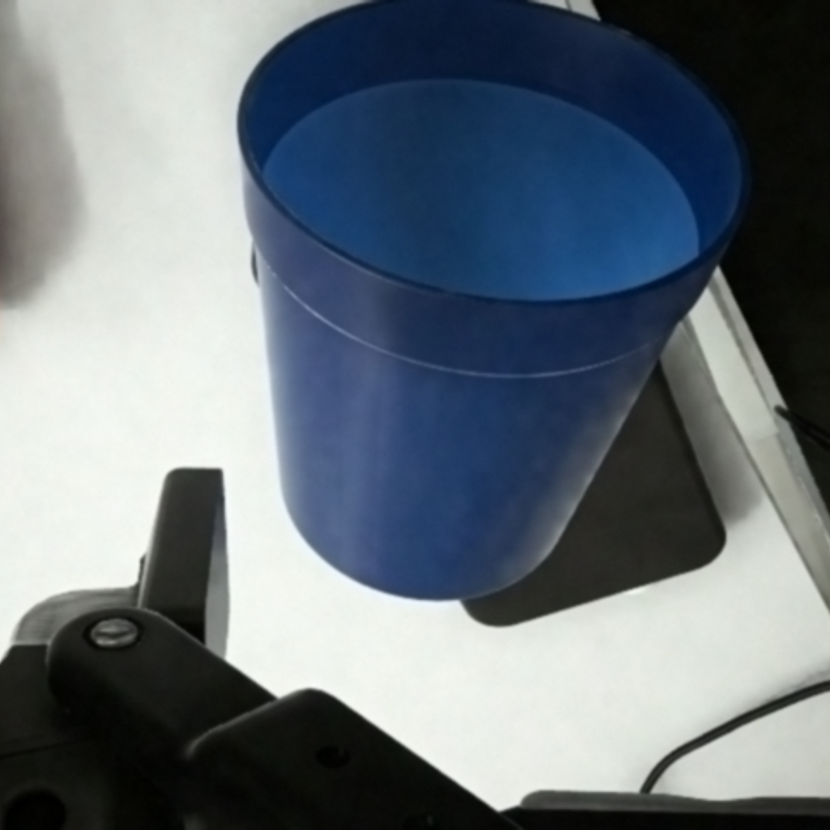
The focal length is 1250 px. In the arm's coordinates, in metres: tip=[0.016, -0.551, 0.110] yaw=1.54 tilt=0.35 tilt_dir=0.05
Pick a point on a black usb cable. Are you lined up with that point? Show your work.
Black usb cable: at (798, 697)
Spot straight below the gripper: (531, 423)
Gap right in the picture: about 0.109 m
Gap up in the picture: about -0.173 m
Picture right, in the arm's axes = (cos(yaw), sin(yaw)) = (cos(1.54), sin(1.54)) = (0.031, 1.000)
Picture up, in the arm's axes = (-sin(yaw), cos(yaw)) = (-1.000, 0.031)
Move = gap right * picture right + gap up * picture up = 0.109 * (0.031, 1.000) + (-0.173) * (-1.000, 0.031) = (0.176, 0.104) m
Goal = tip + move = (0.016, -0.551) + (0.176, 0.104) = (0.192, -0.447) m
Distance to move = sqrt(0.176^2 + 0.104^2) = 0.204 m
Lined up (within 0.02 m)? 0.204 >= 0.02, so no
